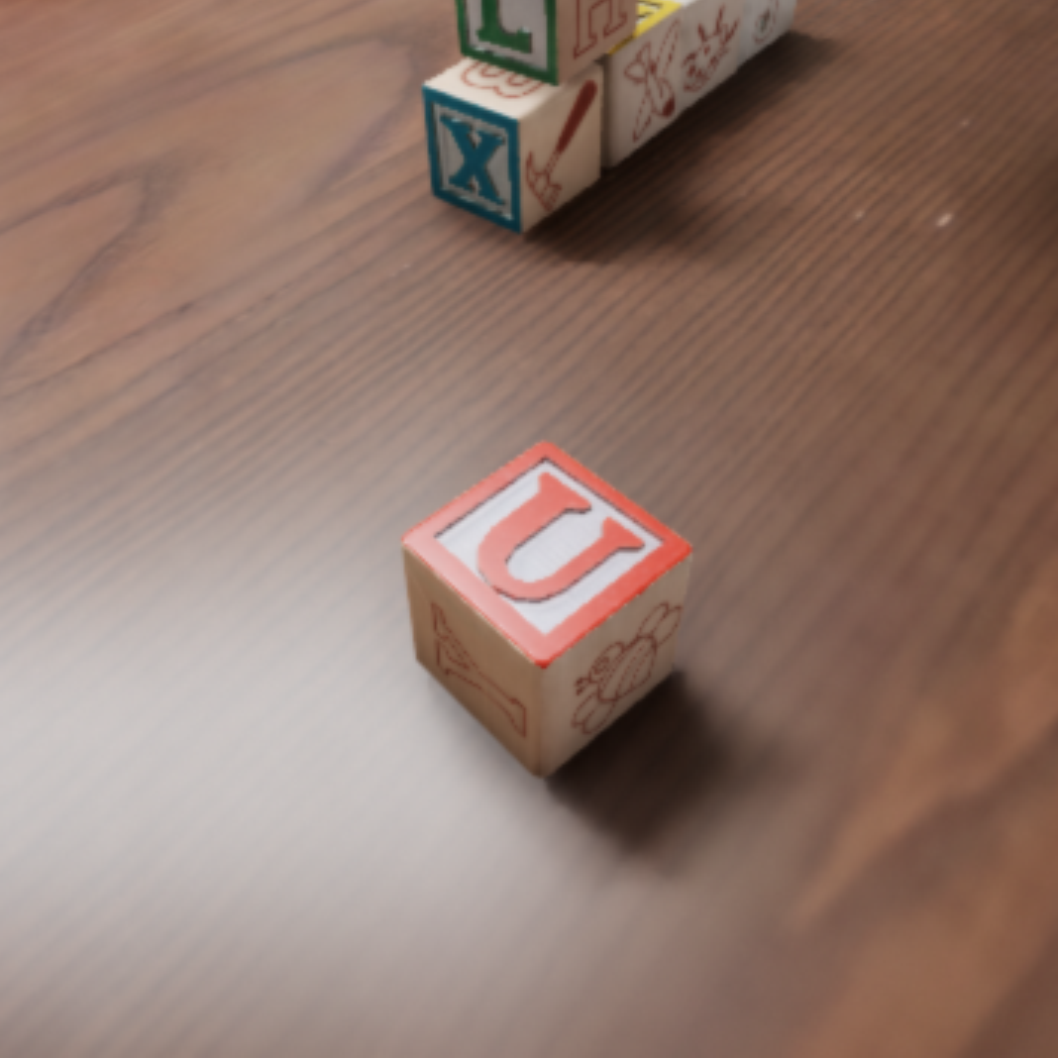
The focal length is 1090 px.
the block located at x=512, y=164_width ... 0.04 m
measured depth of the block located at x=512, y=164 ... 0.24 m
